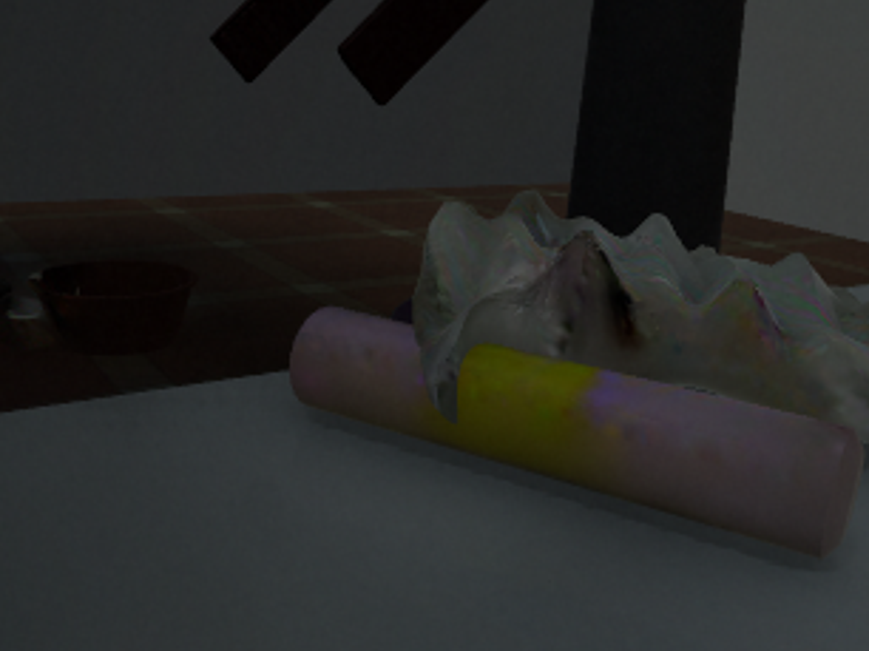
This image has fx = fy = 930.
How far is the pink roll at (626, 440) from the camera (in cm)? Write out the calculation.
Actual size ≈ 15.3 cm
Edges: (289, 356), (857, 498)
Size in pixels = √((857 - 289)² + (498 - 356)²) = 585 px
Distance = focal length × actual size / size in pixels = 930 × 15.3 / 585 = 24.3 cm
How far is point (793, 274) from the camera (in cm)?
30.1
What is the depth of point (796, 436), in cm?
20.7
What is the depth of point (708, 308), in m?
0.28
